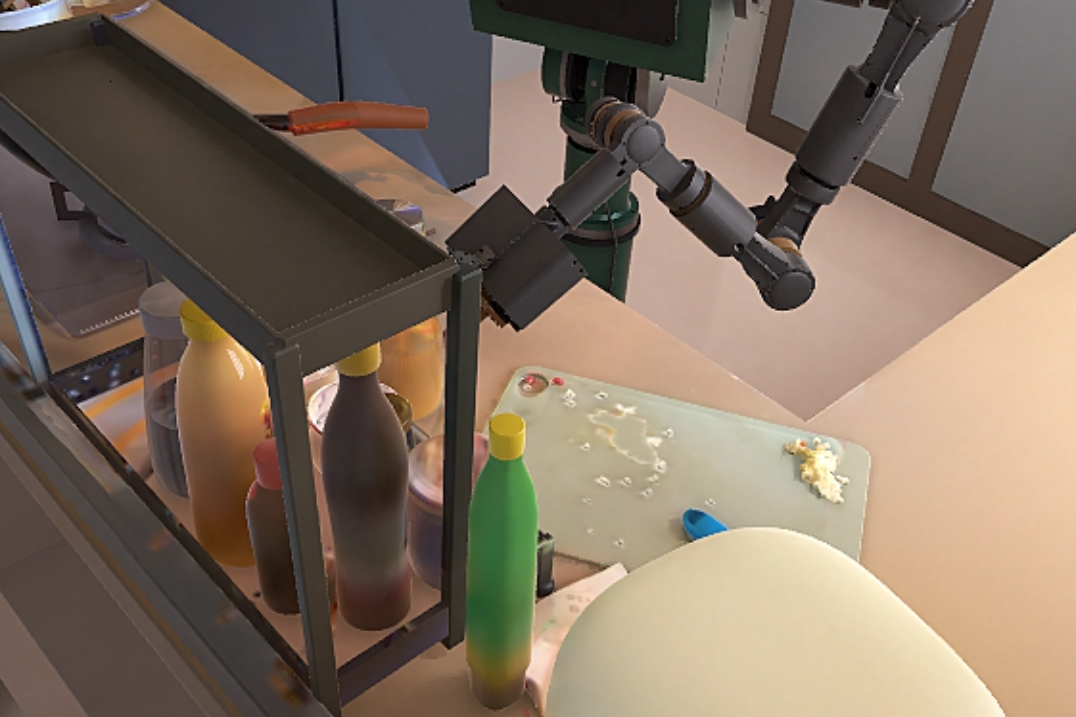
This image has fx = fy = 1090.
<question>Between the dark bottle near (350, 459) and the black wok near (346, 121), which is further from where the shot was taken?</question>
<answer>My answer is the black wok.</answer>
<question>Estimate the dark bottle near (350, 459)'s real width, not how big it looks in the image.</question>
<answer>Approximately 56 mm.</answer>
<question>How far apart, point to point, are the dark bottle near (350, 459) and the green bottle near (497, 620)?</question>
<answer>I'd say 148 mm.</answer>
